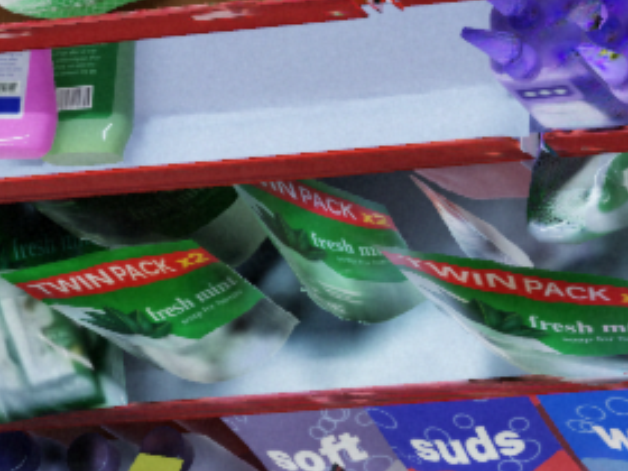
| closer to viewer the spot at pixel column 586, row 1 vs the spot at pixel column 418, row 445 | spot at pixel column 586, row 1 |
| depth to the spot at pixel column 568, row 209 (m) | 3.78 |
| sensor-to-spot at pixel column 584, row 395 distance (m) | 4.11 |
| the spot at pixel column 541, row 30 camera range (m) | 3.51 |
| the spot at pixel column 586, row 1 ↔ the twin pack at column 579, row 330 distance (m) | 0.43 |
| estimated depth of the twin pack at column 579, row 330 (m) | 3.81 |
